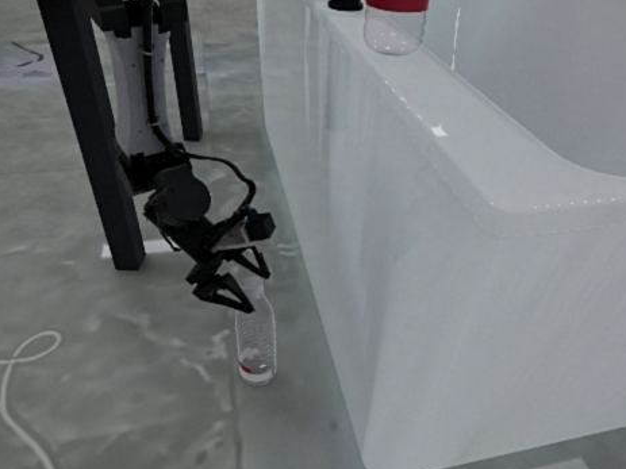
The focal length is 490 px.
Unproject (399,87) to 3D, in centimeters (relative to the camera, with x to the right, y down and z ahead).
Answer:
(7.8, -13.3, 43.5)

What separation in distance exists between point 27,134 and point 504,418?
1588mm

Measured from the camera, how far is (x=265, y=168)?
1.454 metres

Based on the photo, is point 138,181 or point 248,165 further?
point 248,165

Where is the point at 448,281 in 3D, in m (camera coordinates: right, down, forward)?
(0.106, 0.037, 0.373)

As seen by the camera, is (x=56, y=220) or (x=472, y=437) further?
(x=56, y=220)

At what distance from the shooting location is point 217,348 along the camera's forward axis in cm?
91.6

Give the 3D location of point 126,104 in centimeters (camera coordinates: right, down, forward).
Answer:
(-22.1, -15.5, 59.4)

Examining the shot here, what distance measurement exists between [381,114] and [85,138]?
0.623m

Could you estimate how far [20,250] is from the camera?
112.6cm

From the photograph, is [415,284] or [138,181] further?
[138,181]

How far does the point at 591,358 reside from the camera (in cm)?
49.9

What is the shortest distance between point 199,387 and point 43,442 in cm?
23.6

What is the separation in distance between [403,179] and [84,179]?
46.15 inches

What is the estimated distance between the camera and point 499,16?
55.77 inches

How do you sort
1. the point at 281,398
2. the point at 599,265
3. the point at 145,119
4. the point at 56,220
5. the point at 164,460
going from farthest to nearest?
the point at 56,220 → the point at 281,398 → the point at 164,460 → the point at 145,119 → the point at 599,265

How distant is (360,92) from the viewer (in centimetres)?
55.0

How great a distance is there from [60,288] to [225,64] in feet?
4.701

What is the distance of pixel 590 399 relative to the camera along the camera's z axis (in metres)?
0.609

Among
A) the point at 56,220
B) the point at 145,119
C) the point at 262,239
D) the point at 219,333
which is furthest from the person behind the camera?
the point at 56,220

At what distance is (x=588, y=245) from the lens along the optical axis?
1.109 feet

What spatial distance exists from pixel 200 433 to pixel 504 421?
46.4 centimetres

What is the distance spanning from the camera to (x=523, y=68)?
4.279ft
